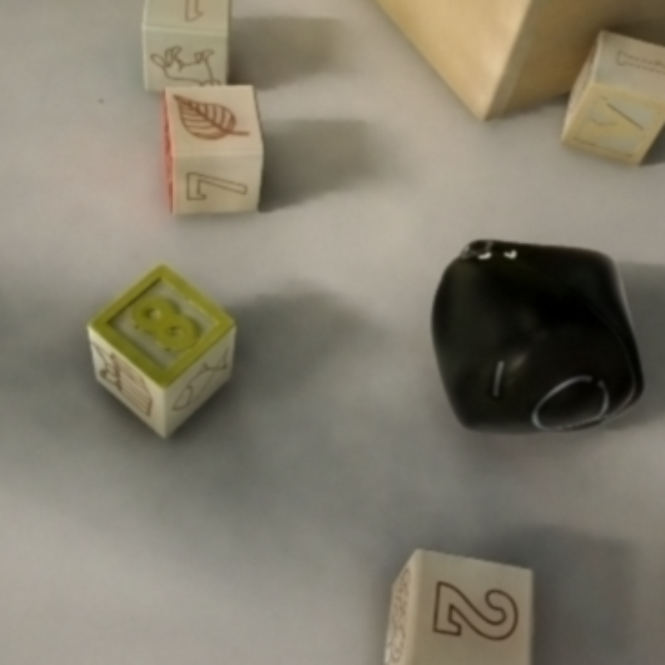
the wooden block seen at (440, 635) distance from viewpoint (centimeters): 21.3
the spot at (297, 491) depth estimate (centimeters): 26.0
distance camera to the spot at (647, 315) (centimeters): 31.4
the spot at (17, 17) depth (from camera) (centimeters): 35.0
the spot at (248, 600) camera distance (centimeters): 24.1
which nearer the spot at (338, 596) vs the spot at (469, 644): spot at (469, 644)
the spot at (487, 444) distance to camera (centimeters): 27.8
